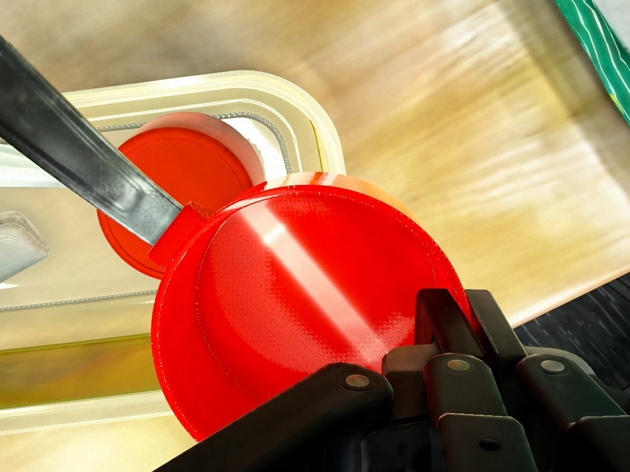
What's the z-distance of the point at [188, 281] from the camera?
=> Approximately 181 mm.
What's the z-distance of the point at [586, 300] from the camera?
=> Approximately 1370 mm.
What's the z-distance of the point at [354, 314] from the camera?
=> Approximately 190 mm.
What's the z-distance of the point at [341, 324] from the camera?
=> Approximately 191 mm.
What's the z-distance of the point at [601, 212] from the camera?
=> Approximately 297 mm.
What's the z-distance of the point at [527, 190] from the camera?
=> Approximately 294 mm.
